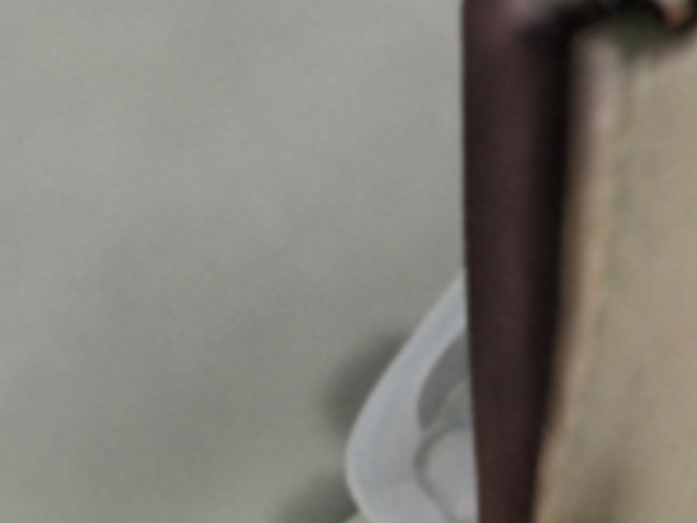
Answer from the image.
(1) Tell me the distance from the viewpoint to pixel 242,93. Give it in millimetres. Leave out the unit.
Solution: 403
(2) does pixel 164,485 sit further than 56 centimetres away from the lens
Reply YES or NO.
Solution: NO
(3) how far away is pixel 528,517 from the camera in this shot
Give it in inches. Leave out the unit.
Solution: 4.9
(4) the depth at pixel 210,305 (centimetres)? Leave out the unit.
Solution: 42.8
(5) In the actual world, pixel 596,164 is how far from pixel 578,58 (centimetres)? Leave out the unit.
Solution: 0.8
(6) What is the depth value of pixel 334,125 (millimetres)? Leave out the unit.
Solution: 414
